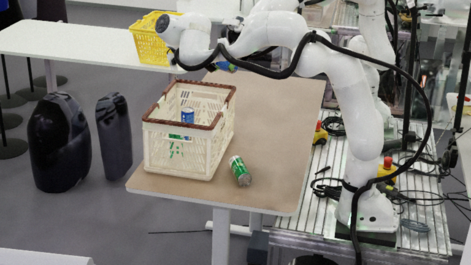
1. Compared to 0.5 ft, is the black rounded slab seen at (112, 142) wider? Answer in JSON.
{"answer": true}
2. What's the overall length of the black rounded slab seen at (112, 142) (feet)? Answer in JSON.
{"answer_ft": 1.8}
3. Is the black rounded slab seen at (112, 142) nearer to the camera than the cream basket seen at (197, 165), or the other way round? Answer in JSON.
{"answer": "cream basket"}
